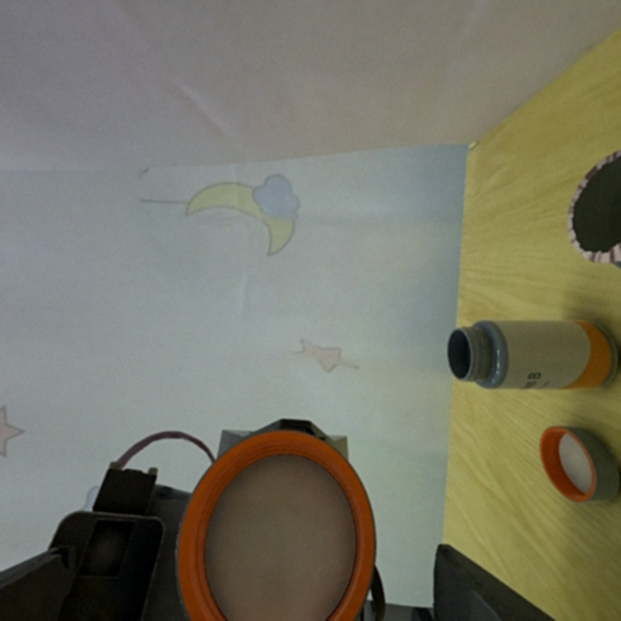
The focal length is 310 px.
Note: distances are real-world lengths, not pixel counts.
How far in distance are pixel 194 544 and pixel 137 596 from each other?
76 mm

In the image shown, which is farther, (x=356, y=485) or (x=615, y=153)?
(x=615, y=153)

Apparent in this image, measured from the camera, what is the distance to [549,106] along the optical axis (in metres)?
0.265

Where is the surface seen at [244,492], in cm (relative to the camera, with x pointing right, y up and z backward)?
(-2.1, -5.7, -9.6)

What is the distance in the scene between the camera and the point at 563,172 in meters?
0.251

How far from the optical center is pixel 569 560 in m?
0.245

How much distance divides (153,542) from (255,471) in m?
0.077

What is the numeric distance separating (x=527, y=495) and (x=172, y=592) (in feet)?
1.017

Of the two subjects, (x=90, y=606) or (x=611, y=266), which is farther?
(x=611, y=266)

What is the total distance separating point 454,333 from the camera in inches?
9.44

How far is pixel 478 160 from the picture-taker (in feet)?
1.241

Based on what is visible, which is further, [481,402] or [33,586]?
[481,402]

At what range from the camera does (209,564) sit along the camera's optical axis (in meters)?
0.085

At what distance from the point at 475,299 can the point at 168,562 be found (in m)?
0.386

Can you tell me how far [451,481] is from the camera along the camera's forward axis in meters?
0.450

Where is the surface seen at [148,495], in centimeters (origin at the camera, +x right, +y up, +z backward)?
(-7.7, -8.8, -14.7)

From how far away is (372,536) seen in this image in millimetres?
79

